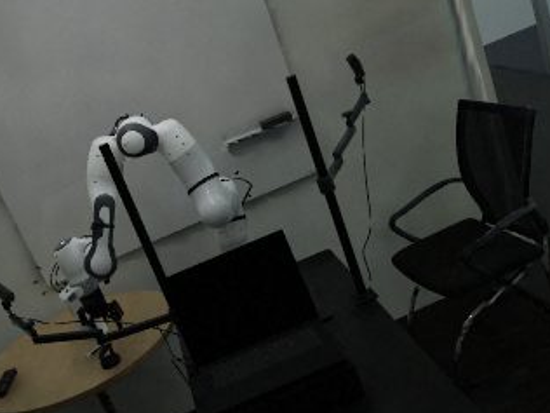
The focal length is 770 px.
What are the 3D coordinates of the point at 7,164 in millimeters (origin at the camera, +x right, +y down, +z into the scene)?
(-1017, -159, 2900)

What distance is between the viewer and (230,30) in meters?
2.991

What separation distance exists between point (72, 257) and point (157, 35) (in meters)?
0.999

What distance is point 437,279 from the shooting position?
9.445 feet

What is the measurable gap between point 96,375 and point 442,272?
1.329 m

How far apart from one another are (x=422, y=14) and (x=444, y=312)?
1282 millimetres

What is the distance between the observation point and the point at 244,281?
6.742 feet

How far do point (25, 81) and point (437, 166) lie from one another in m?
1.746

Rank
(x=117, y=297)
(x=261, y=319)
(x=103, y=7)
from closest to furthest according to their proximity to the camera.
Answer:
1. (x=261, y=319)
2. (x=103, y=7)
3. (x=117, y=297)

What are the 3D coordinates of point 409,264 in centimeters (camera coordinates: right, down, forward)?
(53.2, 22.9, 305.9)

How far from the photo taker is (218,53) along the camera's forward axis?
300.0cm

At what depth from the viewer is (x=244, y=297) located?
2049 millimetres

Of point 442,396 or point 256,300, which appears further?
point 256,300

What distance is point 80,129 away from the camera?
2938 mm

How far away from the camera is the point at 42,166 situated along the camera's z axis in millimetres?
2934

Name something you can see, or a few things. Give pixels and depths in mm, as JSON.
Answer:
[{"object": "mesh back chair", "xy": [488, 161], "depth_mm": 3019}, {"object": "laptop computer", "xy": [277, 344], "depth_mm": 1994}]

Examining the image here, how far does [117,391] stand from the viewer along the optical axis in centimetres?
327.7

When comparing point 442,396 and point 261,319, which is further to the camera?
point 261,319
